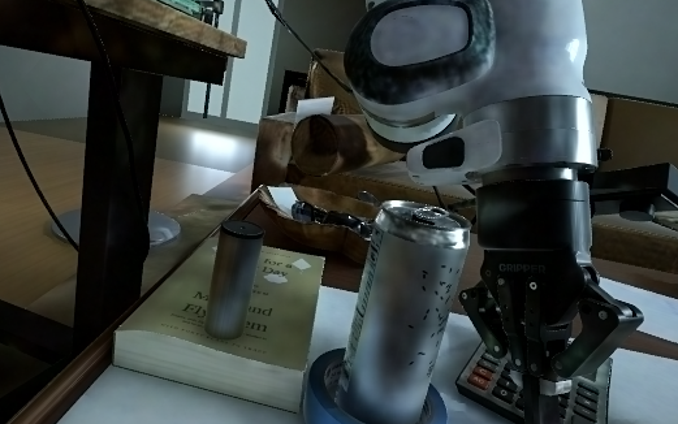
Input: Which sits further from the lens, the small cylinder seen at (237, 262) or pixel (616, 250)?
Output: Pixel (616, 250).
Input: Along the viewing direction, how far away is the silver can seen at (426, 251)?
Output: Roughly 23.7 centimeters.
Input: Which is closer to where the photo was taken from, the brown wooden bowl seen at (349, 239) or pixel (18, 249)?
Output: The brown wooden bowl seen at (349, 239).
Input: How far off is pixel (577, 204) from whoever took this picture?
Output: Roughly 30.0 centimeters.
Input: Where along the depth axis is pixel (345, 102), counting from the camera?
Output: Roughly 179.9 centimeters.
